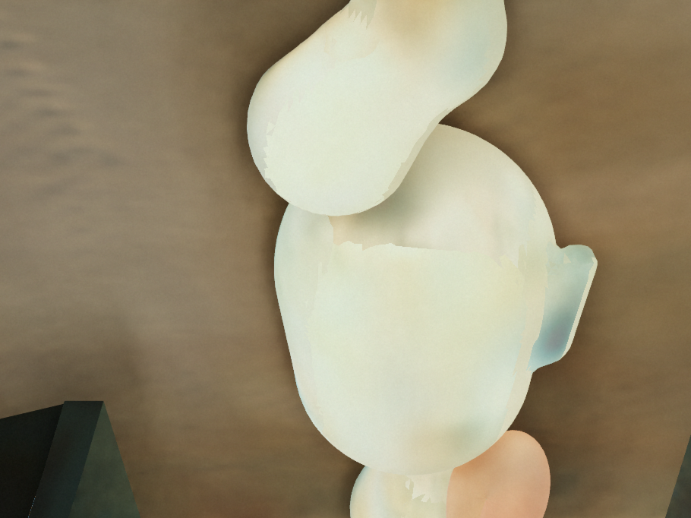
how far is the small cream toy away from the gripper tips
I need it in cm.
2.0 centimeters away.

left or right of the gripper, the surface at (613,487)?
My answer: right.

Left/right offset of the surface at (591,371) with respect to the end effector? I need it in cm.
I'd say 2.6 centimeters to the right.

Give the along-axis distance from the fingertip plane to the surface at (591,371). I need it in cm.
About 3.5 centimeters, forward only.

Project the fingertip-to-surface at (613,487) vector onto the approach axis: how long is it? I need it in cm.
3.5 centimeters forward.

